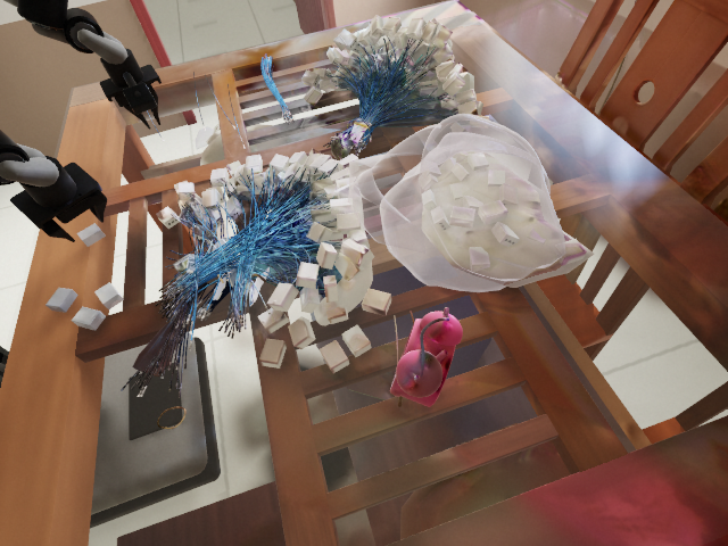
Give the 3D distance separating the block at (x=64, y=302) and the translucent bag at (x=486, y=174). Round it.
=> 63 cm
Give the 3D distance separating the pink alarm clock at (x=416, y=364) and pixel (x=316, y=319). Round it.
=> 20 cm
Give the 3D distance separating pixel (x=275, y=183) and pixel (x=337, y=265). Round it.
=> 24 cm
Give the 3D distance separating pixel (x=163, y=354) and pixel (x=380, y=41). Round it.
=> 75 cm
